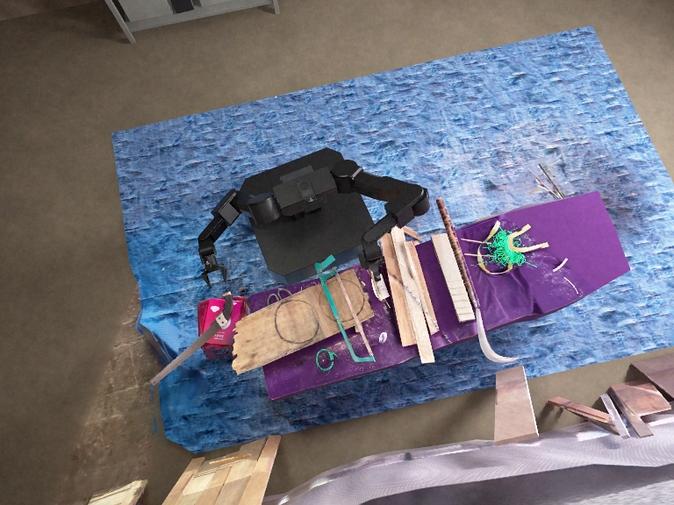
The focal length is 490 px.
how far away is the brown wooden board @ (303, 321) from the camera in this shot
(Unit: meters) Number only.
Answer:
2.10
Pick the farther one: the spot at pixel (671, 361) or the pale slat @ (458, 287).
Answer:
spot at pixel (671, 361)
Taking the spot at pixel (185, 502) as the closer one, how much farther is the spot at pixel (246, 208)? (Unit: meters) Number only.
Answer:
0.37
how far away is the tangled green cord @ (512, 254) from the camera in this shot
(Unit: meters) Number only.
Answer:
2.20
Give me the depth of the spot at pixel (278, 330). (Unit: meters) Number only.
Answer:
2.08
